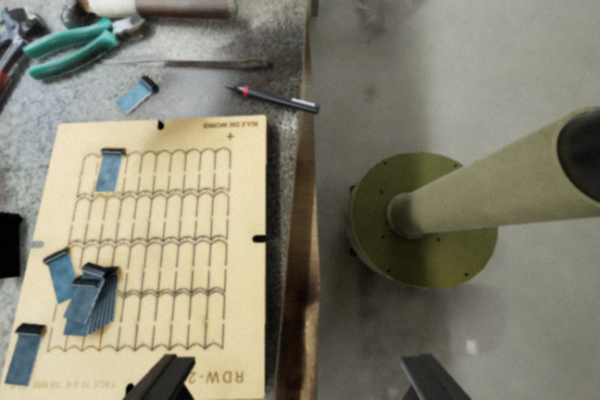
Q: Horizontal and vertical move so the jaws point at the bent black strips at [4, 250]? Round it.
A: 32 cm to the left / 1 cm up
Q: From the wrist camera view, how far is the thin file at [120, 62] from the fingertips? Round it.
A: ~41 cm
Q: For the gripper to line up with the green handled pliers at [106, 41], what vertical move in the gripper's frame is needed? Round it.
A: 27 cm up
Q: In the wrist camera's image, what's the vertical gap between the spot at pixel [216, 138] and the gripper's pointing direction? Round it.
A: 13 cm up
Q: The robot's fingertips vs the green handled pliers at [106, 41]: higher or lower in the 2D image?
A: lower
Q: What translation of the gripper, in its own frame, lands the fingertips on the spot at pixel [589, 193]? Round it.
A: 38 cm to the right / 7 cm up / 19 cm forward
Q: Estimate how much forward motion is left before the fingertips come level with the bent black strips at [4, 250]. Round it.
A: ~14 cm
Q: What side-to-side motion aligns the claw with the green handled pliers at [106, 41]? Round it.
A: 26 cm to the left
